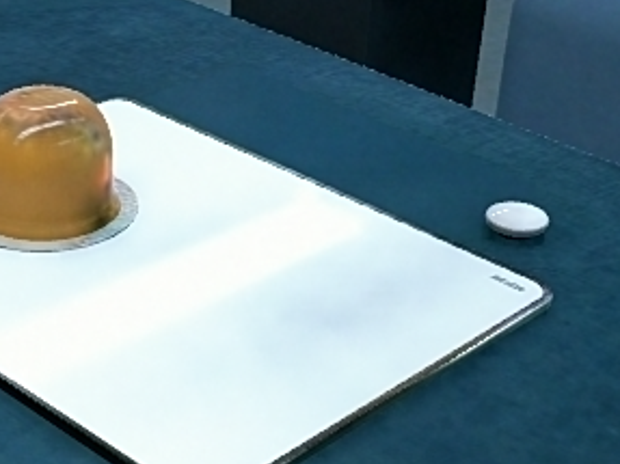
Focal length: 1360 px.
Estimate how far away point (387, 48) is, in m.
0.991
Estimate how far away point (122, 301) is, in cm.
58.6
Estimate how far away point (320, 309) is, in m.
0.581
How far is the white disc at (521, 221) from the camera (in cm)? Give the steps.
Real size ~ 2.9 cm
Opposite edges: (486, 221), (548, 221)
Apparent size = 548 - 486 = 62 px
Distance from the camera = focal length * real size / apparent size = 1360 * 2.9 / 62 = 63.6 cm
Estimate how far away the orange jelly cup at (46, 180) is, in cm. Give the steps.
Real size ~ 7.8 cm
Opposite edges: (46, 86), (46, 251)
Apparent size = 251 - 86 = 165 px
Distance from the camera = focal length * real size / apparent size = 1360 * 7.8 / 165 = 64.3 cm
